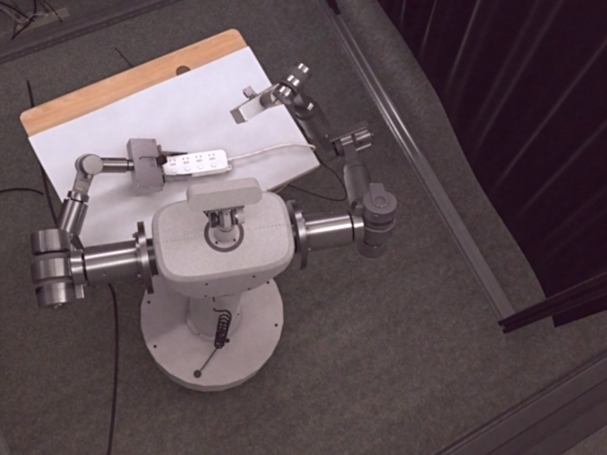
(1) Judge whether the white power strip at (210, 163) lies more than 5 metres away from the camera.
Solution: No.
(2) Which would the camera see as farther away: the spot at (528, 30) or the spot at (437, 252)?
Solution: The spot at (437, 252).
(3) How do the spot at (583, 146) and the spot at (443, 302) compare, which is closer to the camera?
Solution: The spot at (583, 146).
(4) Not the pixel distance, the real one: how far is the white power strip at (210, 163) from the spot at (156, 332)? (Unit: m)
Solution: 0.65 metres.
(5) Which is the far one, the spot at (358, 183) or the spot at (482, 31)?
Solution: The spot at (482, 31).
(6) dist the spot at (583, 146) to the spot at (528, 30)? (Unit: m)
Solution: 0.43 metres.
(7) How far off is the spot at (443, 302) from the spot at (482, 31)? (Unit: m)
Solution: 1.11 metres.
